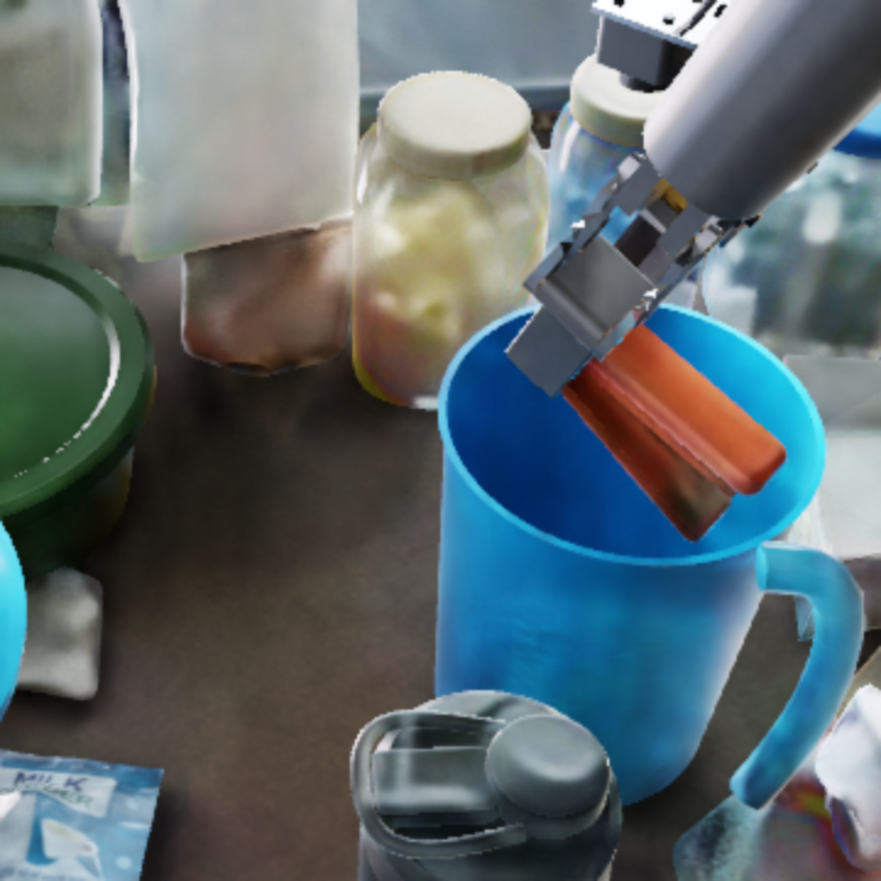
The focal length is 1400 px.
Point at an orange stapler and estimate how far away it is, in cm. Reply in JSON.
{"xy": [652, 419], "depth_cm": 48.4}
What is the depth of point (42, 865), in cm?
51.1
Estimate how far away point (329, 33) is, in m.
0.69
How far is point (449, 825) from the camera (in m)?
0.38
